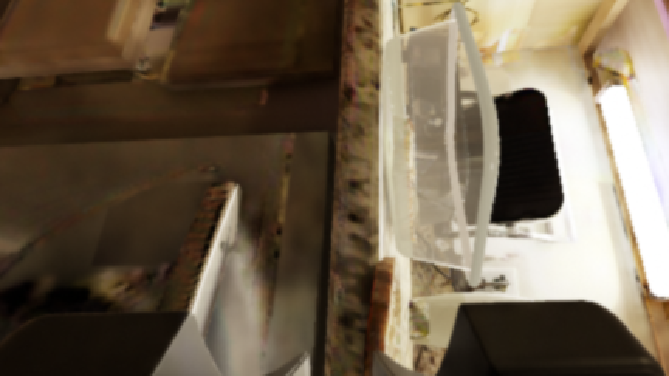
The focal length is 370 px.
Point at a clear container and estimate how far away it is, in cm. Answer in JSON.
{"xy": [459, 113], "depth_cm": 19.2}
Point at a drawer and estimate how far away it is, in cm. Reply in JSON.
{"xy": [284, 34], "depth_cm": 31.6}
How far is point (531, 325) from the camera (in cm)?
4.3
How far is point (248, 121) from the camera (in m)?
0.306
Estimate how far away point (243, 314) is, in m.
0.229
